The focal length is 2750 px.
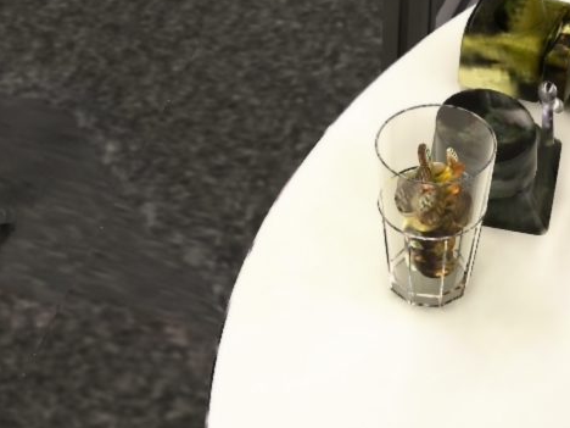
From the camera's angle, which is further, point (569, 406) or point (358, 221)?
point (358, 221)

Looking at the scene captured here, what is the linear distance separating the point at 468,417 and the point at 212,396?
161mm

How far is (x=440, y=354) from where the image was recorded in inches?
69.20

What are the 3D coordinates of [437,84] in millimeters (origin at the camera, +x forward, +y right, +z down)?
(1954, 109, -92)

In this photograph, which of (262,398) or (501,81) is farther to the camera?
(501,81)

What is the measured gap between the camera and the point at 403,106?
193.7cm

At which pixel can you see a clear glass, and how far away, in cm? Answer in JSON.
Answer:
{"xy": [447, 201], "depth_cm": 171.0}

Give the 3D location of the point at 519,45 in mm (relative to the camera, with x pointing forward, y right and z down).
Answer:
(1915, 163, -117)

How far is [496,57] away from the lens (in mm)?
1923

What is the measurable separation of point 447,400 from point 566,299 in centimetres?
12.2

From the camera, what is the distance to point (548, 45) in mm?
1913

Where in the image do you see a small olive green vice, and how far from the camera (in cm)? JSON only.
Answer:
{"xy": [499, 29], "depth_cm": 191.9}

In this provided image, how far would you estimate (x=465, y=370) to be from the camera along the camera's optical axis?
174.7 cm

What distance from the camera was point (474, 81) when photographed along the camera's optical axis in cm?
194.4

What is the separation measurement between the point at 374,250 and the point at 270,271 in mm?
71

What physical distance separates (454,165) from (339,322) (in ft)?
0.42

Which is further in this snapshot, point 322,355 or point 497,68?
point 497,68

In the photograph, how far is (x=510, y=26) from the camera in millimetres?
1914

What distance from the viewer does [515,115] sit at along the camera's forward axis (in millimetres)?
1850
